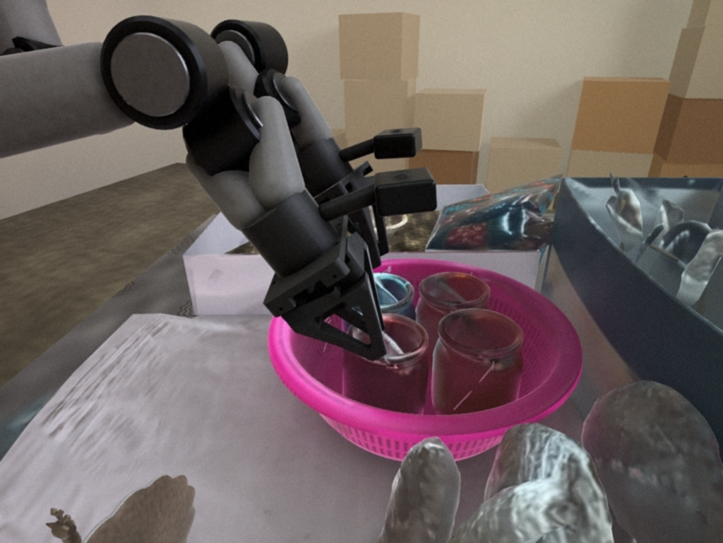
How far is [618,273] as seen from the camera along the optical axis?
36.3 centimetres

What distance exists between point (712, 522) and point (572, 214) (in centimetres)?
31.0

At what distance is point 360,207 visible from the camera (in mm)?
330

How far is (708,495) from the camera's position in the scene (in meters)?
0.252

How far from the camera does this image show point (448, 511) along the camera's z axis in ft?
0.959

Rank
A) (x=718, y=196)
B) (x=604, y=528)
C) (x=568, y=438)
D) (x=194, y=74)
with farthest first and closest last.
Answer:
(x=718, y=196)
(x=194, y=74)
(x=568, y=438)
(x=604, y=528)

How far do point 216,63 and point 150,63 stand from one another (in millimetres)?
44

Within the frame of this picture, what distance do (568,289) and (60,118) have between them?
1.569 ft

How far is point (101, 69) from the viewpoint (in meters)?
0.275

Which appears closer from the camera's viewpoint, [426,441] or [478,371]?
[426,441]

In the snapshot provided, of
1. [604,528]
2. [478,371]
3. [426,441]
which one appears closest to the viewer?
[604,528]

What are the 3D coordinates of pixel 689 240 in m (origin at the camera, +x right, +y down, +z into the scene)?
(0.300, -0.028, 0.417)

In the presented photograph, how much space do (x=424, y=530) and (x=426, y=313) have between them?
0.240 metres

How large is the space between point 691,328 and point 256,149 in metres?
0.303

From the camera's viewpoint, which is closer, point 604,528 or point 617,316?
point 604,528

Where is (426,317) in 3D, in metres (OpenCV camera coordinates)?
(0.070, 0.050, 0.496)

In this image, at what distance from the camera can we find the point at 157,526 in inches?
9.80

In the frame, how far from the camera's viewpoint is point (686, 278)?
382 millimetres

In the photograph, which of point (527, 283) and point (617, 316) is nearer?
point (617, 316)

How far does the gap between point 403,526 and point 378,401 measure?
11.9 cm

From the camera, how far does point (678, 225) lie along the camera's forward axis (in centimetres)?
43.5

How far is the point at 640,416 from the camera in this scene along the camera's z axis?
0.301 metres

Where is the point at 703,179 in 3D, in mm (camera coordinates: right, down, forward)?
(416, -111, 554)
